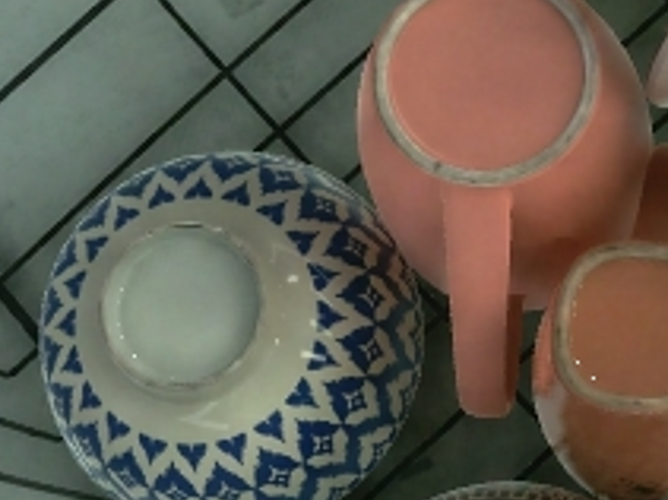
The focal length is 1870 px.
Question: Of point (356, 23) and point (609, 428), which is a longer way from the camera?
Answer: Point (356, 23)

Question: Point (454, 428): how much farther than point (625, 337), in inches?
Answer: About 4.6 inches

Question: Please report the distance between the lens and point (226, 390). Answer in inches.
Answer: About 20.2 inches

